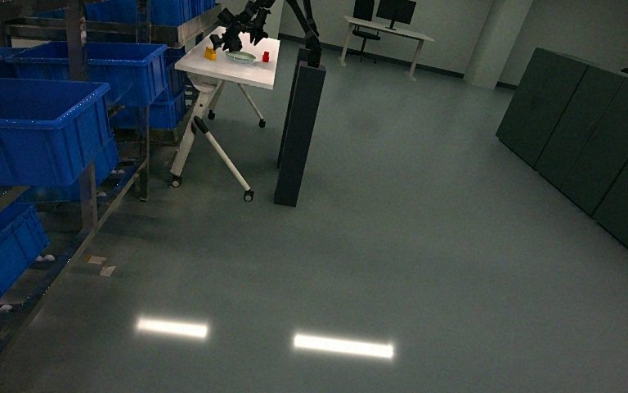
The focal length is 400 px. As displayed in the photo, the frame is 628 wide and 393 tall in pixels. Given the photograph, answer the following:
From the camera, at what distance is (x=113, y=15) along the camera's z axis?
6.378ft

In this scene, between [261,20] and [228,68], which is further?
[261,20]

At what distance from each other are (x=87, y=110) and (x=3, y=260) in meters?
0.55

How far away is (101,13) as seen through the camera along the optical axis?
1.94 m

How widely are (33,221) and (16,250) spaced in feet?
0.39

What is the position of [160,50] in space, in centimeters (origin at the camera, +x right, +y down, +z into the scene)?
(-62.6, -59.6, 162.5)

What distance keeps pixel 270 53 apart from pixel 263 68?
46.4cm

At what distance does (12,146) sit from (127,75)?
64.1cm

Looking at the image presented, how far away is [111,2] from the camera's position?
75.45 inches

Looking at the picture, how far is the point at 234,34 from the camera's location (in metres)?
2.06

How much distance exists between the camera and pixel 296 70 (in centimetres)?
259.1

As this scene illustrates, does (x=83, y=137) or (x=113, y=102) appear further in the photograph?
(x=113, y=102)

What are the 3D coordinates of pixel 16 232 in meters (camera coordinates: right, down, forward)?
(-0.937, 0.112, 1.254)

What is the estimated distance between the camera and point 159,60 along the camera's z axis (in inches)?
65.62

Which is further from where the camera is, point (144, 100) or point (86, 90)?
point (144, 100)

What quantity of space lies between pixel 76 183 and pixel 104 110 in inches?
23.64

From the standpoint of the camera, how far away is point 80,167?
1042 mm

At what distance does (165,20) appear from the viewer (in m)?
1.97

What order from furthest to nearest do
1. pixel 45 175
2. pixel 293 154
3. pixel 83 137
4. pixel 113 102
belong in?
pixel 293 154, pixel 113 102, pixel 83 137, pixel 45 175

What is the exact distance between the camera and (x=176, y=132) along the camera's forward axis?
218.0cm

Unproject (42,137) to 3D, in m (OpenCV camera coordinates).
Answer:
(-0.624, -0.135, 0.916)

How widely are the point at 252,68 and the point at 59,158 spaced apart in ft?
4.90

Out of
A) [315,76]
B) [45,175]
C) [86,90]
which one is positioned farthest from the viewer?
[315,76]
